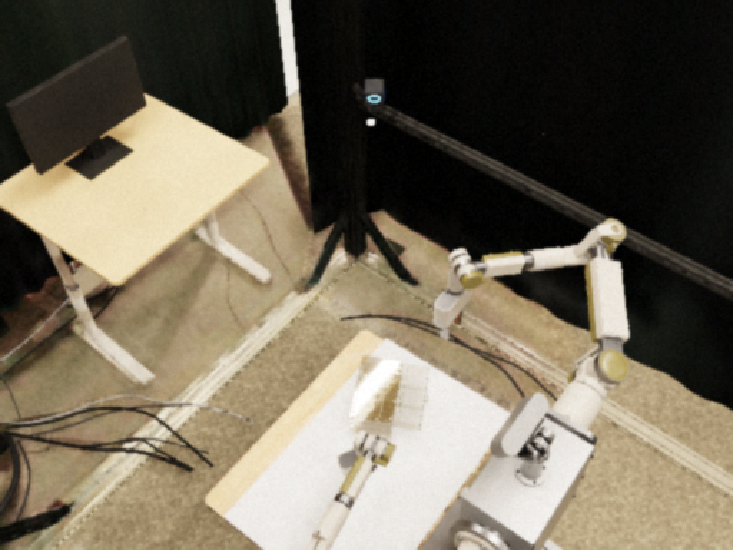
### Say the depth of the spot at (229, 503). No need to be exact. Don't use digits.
Two hundred twenty-seven centimetres

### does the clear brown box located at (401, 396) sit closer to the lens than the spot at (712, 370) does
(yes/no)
Yes

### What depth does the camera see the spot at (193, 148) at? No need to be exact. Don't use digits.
Three hundred seven centimetres

